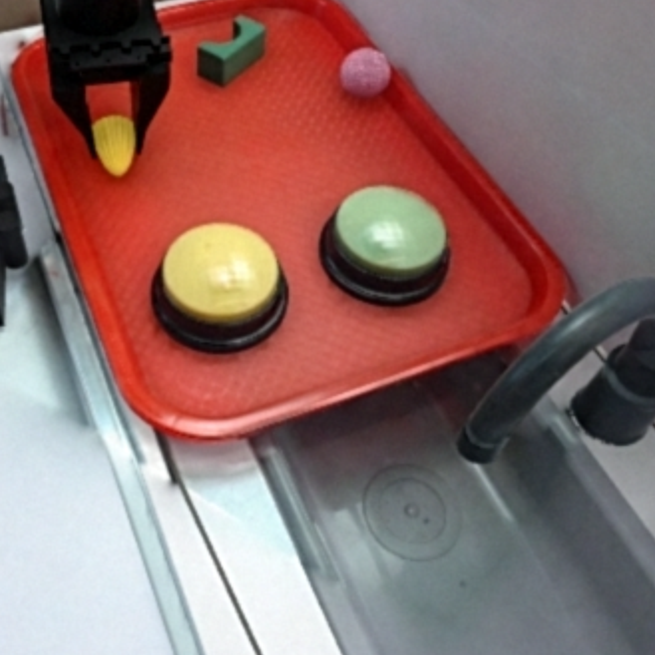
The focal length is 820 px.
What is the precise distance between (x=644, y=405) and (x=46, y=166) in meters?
0.41

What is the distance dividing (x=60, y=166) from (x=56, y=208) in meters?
0.05

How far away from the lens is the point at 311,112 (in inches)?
25.63

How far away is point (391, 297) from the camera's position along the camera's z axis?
1.770ft

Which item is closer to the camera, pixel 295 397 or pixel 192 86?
pixel 295 397

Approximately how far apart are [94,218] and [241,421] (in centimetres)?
19.2

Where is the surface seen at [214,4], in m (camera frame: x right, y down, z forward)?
(-0.101, -0.290, 0.704)

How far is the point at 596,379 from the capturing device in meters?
0.51

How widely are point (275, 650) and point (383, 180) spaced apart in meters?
0.33

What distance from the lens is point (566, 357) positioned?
38.6cm

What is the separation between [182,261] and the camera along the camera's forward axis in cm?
50.3

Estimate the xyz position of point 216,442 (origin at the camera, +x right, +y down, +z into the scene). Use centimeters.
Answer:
(-6.3, 6.3, 46.4)

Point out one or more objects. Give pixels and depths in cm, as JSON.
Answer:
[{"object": "pink ball", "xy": [361, 64], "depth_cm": 63.9}, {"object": "green button", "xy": [365, 235], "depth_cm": 53.2}, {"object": "green block", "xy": [233, 60], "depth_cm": 64.7}, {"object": "yellow button", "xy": [231, 281], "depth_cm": 49.7}, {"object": "yellow toy", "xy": [106, 136], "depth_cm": 57.1}]

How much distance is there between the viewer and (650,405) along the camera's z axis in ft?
1.59

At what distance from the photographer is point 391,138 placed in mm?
643

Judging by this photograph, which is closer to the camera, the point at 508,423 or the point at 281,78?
the point at 508,423

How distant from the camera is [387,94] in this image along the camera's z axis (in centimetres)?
66.8

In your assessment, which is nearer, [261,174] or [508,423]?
[508,423]
